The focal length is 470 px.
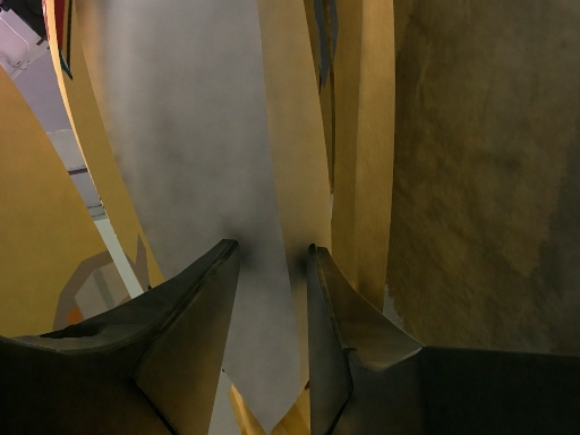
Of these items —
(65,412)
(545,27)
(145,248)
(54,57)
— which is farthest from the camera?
(145,248)

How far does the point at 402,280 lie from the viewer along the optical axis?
6.41 inches

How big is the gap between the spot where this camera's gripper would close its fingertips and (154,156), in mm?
46

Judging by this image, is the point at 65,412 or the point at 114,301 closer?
the point at 65,412

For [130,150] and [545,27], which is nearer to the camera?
[545,27]

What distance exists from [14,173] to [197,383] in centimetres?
10.8

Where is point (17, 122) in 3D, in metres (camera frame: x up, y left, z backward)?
(0.032, 0.091, -0.159)

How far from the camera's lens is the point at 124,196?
26.0cm

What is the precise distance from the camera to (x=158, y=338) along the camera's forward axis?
0.079 meters

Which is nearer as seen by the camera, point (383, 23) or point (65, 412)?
point (65, 412)

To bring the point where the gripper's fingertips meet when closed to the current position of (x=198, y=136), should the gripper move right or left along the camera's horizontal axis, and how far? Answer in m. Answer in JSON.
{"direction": "left", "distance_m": 0.020}

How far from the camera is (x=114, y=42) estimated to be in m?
0.141

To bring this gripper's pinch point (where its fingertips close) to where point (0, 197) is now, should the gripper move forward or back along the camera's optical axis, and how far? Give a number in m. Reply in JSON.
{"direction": "forward", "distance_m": 0.021}

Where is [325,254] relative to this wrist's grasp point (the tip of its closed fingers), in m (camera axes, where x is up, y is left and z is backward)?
(-0.005, -0.015, 0.007)

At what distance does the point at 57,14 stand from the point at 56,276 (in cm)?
11.9

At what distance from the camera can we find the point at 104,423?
0.204ft

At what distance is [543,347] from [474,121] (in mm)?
47

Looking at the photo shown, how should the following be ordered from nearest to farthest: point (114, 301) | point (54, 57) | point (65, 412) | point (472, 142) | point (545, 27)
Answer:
point (65, 412)
point (545, 27)
point (472, 142)
point (54, 57)
point (114, 301)

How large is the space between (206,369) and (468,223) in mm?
71

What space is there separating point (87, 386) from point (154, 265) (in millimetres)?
239

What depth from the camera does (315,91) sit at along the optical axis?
12.6cm

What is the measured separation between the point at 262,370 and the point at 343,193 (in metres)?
0.080

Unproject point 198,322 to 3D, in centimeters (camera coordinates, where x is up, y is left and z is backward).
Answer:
(-2.3, 2.0, -10.4)

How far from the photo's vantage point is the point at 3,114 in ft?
0.504

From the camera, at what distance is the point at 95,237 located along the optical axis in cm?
20.3

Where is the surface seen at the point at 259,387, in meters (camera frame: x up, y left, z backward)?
(-0.075, 0.013, -0.208)

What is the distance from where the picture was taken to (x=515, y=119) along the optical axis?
0.085 metres
